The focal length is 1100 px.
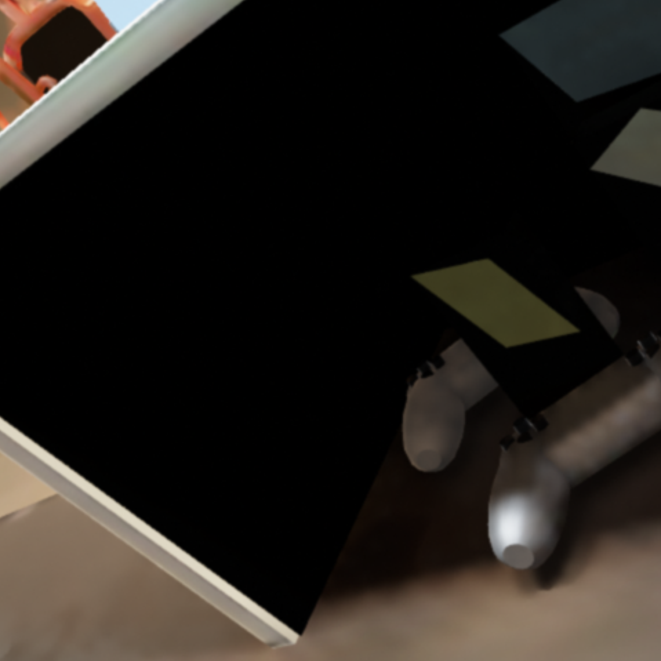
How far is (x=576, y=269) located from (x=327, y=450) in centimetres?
21.5

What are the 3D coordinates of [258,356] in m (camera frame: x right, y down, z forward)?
(-0.048, 0.017, 0.734)

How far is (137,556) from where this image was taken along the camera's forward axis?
898 mm

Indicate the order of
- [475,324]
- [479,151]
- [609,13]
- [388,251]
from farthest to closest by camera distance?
[388,251] > [479,151] > [475,324] > [609,13]

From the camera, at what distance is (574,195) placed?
731 mm

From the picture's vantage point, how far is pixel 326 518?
2.269 ft

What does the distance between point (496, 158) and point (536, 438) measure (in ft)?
0.797

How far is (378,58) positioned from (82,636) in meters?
0.484

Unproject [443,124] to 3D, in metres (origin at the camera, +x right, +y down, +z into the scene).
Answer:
(0.077, -0.140, 0.745)

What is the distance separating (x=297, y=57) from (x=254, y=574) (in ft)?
1.161

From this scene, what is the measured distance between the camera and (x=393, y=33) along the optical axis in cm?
72.3

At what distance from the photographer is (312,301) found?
2.577ft

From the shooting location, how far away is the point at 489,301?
602mm

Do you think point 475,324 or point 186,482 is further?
point 186,482

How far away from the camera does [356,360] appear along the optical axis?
0.776 metres

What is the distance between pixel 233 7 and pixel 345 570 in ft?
1.219

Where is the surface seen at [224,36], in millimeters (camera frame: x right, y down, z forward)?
(-75, -209, 781)

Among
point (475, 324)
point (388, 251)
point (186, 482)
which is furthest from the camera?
point (388, 251)

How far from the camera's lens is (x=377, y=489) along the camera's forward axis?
715 mm

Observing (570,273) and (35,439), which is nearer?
(35,439)

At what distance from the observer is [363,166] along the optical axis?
79.1 centimetres

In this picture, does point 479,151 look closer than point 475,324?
No

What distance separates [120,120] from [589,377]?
1.263 feet
